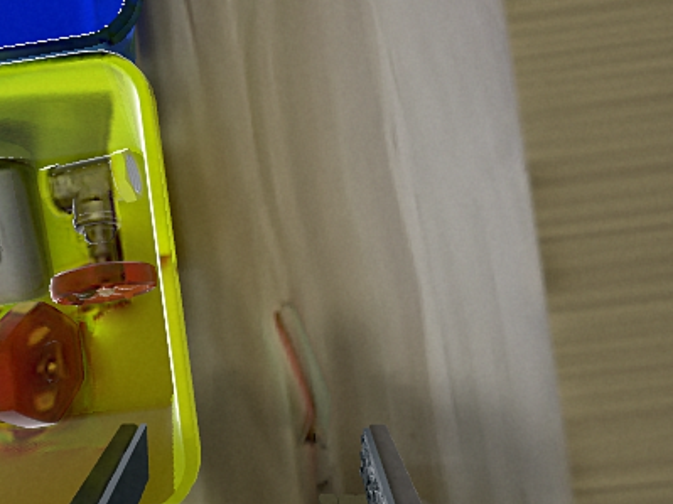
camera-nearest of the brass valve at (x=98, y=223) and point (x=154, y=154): Point (x=154, y=154)
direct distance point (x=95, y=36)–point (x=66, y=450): 0.18 meters
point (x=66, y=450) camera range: 0.21 meters
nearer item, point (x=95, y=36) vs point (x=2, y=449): Point (x=95, y=36)
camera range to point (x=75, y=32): 0.25 meters
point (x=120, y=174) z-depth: 0.22 meters
